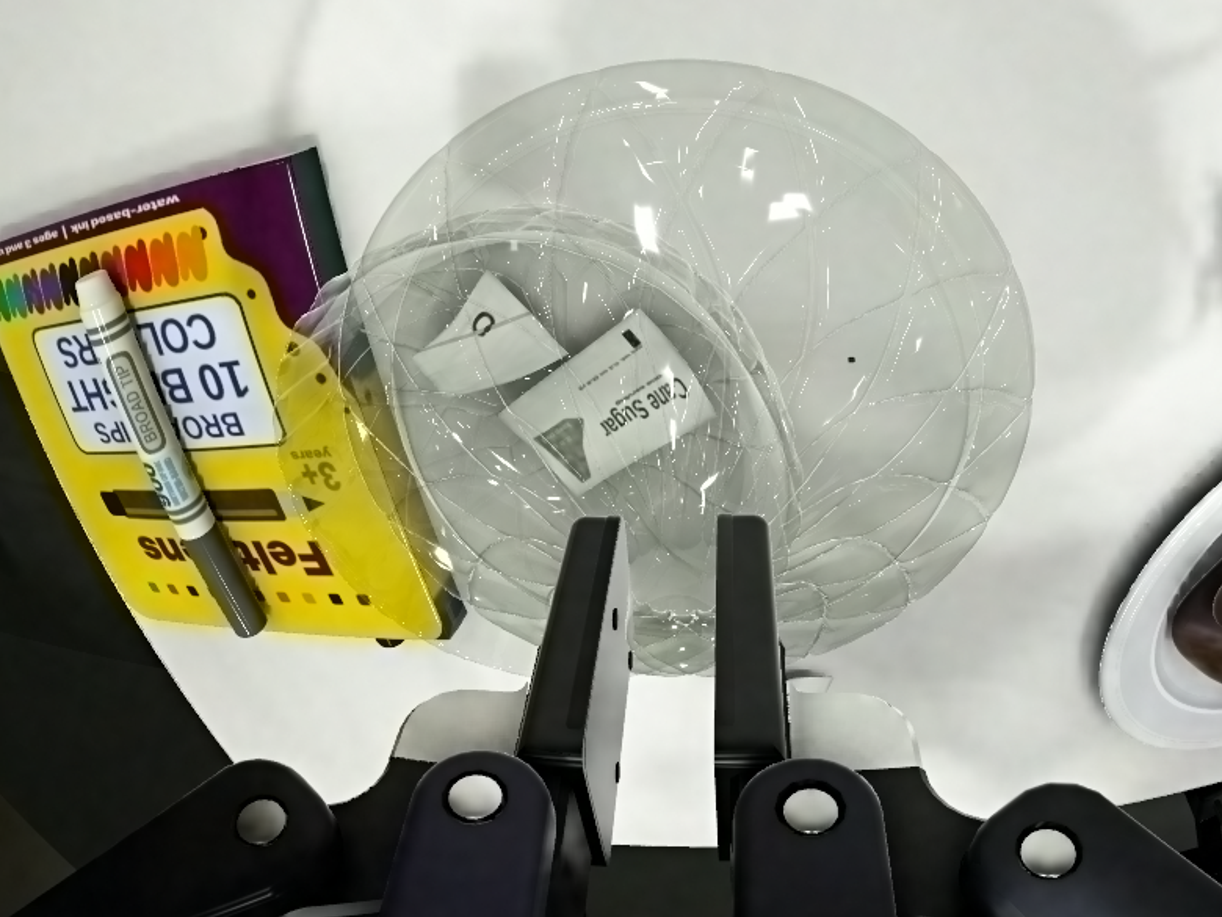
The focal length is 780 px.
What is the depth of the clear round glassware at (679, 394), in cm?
10.8
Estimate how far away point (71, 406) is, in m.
0.21
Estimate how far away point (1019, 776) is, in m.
0.30
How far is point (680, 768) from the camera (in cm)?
30.2
